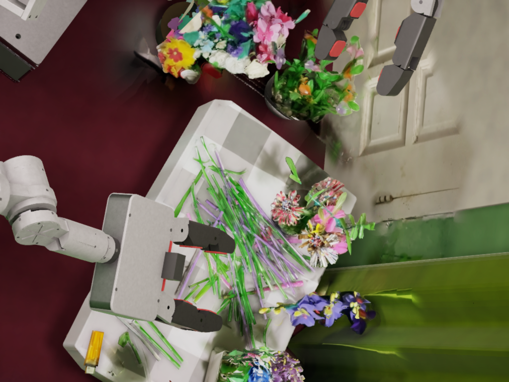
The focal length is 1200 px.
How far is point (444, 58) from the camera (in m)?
2.383
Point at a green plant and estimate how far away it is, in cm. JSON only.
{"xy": [299, 89], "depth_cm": 261.0}
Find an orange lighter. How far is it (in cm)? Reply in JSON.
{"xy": [95, 340], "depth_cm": 227.5}
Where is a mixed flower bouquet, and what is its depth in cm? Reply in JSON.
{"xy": [203, 21], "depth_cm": 253.5}
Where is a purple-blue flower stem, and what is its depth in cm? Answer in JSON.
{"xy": [299, 313], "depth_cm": 241.7}
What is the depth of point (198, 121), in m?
2.440
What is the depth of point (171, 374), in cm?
234.1
